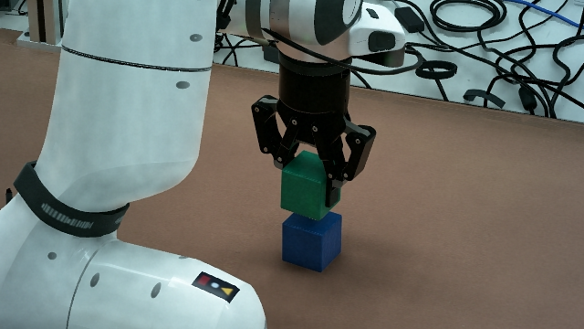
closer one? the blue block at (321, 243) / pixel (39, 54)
The blue block at (321, 243).
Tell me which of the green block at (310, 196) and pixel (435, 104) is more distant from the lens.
Pixel (435, 104).
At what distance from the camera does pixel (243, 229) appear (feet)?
~6.9 ft.
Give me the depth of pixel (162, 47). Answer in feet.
~4.2 ft.
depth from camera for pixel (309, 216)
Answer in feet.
~6.5 ft.
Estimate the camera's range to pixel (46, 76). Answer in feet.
~7.9 ft.
